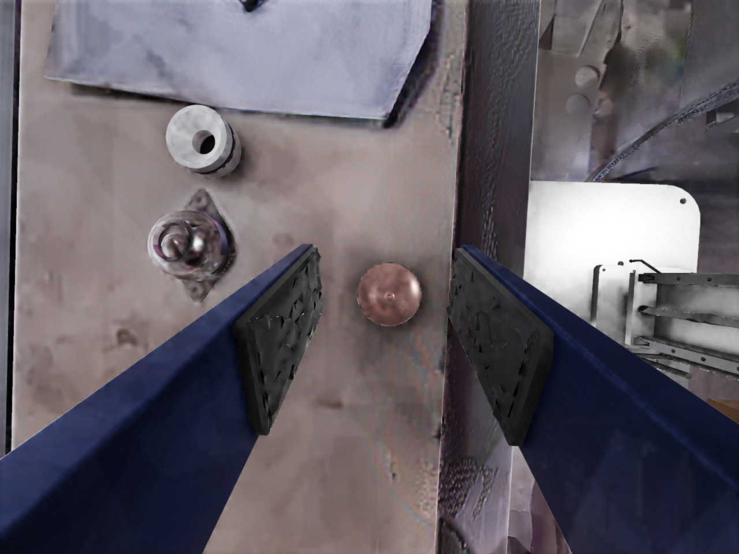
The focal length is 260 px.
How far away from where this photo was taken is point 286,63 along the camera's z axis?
0.111 meters

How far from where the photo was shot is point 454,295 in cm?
8.6

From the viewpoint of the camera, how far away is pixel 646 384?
28 mm

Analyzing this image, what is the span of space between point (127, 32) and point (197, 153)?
69mm

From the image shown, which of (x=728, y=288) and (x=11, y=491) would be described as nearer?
(x=11, y=491)

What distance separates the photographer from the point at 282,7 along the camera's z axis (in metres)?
0.111

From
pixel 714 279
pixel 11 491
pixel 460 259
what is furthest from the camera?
pixel 714 279

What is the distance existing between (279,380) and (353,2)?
148 millimetres

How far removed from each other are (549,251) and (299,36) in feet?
2.002

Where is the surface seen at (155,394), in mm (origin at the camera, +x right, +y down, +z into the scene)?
(-23, 13, 28)

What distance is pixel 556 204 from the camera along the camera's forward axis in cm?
55.2

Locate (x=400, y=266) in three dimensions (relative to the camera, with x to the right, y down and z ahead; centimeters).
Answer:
(1.2, -0.4, 10.2)

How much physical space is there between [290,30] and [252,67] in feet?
0.073

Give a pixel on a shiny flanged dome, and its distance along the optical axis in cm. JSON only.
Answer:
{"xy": [202, 259], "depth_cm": 10.5}

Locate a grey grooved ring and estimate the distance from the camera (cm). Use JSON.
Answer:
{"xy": [194, 117], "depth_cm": 10.3}

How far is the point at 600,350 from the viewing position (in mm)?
34

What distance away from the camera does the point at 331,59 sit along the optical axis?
11.0 cm

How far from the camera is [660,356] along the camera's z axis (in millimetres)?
499

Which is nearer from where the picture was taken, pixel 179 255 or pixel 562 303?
pixel 179 255
